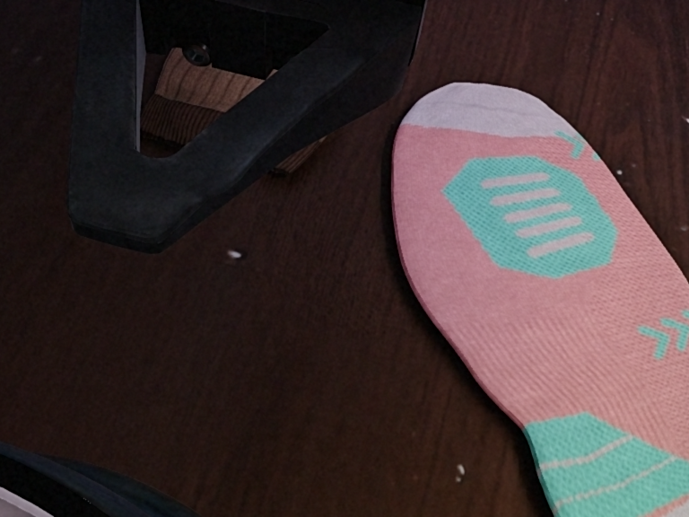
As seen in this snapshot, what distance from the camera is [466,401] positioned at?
0.30 metres

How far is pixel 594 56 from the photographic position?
16.27 inches

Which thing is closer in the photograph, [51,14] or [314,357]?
[314,357]

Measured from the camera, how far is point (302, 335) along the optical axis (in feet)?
1.03

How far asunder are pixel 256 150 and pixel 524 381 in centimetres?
18.1

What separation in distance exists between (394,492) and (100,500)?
0.21 meters

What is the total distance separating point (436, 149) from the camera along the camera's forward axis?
1.186 feet

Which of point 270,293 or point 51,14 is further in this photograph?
point 51,14

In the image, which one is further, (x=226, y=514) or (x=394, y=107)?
(x=394, y=107)

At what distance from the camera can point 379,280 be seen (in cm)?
33.1

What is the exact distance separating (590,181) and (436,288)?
8.3 cm

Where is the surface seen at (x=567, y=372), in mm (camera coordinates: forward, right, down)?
(305, 75, 38)

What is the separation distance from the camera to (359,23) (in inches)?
6.76

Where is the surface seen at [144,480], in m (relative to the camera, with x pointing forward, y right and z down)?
(0.281, -0.062, 0.068)

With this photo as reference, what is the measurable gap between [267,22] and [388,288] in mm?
168

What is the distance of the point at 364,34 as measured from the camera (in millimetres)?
170

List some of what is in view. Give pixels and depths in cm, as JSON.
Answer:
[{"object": "pink sock", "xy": [515, 254], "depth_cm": 33.2}]

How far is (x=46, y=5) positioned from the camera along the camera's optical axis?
0.41m
